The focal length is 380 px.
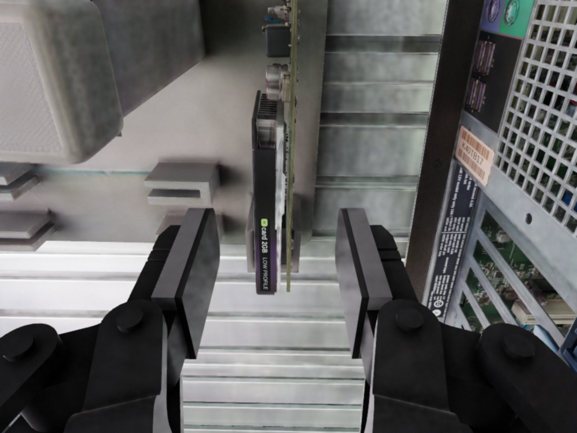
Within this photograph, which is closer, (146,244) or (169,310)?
(169,310)

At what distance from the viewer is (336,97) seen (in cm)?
21.1

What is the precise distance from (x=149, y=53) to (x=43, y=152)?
0.062 meters

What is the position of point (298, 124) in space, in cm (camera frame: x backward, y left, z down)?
(-21.1, -0.6, -5.2)

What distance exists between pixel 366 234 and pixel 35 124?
76 millimetres

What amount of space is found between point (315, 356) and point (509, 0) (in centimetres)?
27.9

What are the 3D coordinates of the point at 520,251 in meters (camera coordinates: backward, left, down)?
(-0.234, -0.144, 0.022)

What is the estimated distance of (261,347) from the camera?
0.335 m

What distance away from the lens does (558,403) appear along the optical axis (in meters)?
0.060

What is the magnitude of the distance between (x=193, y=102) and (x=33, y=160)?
0.465ft

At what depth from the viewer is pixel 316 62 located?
19.4 cm

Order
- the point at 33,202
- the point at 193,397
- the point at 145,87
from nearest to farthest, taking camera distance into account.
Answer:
the point at 145,87, the point at 33,202, the point at 193,397

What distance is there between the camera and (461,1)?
0.168 meters

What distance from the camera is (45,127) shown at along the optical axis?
0.226 ft

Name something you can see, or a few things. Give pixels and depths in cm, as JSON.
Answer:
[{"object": "graphics card", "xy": [270, 243], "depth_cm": 16.3}]

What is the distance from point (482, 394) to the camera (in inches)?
2.75

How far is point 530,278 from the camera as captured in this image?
0.245 meters

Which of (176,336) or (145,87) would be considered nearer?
(176,336)
